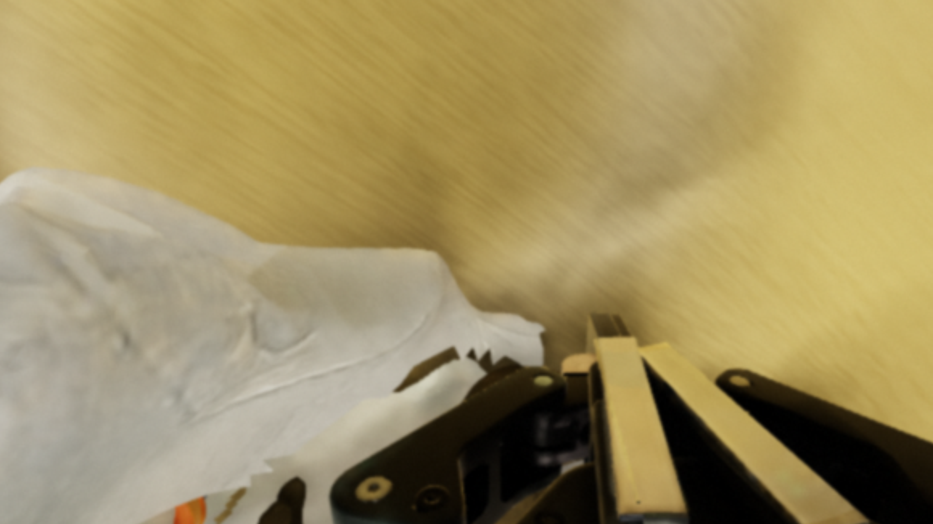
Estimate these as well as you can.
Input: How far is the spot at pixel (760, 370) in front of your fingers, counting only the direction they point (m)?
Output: Approx. 0.049 m.
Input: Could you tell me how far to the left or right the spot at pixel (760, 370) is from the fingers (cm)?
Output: 8.6 cm to the right.
